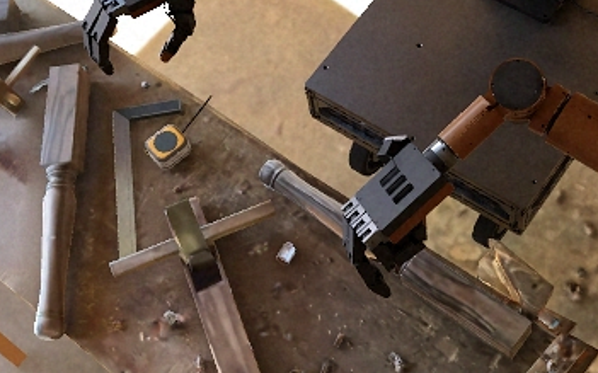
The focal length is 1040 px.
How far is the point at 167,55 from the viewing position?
1768mm

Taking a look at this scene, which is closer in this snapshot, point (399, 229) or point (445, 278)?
point (399, 229)

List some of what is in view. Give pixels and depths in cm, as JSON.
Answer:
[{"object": "turned wooden leg", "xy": [442, 280], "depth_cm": 162.2}]

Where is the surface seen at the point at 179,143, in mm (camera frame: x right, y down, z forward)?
(-209, -75, 1819)

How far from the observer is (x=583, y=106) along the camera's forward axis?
1492mm

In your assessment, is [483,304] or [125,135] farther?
[125,135]

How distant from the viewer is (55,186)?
179.7cm

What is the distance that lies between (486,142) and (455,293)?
0.569 meters

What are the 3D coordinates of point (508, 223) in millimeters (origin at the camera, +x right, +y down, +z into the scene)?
(428, 77, 2142)

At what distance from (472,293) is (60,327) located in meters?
0.664

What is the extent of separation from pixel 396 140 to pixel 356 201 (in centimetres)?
11.1

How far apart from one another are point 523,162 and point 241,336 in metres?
0.737

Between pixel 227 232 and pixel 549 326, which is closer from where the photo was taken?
pixel 549 326

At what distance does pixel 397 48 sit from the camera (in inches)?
87.66

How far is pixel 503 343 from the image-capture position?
156.6 centimetres

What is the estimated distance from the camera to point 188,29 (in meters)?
1.708

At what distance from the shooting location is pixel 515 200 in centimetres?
203.6

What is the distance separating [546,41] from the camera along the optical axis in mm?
2189
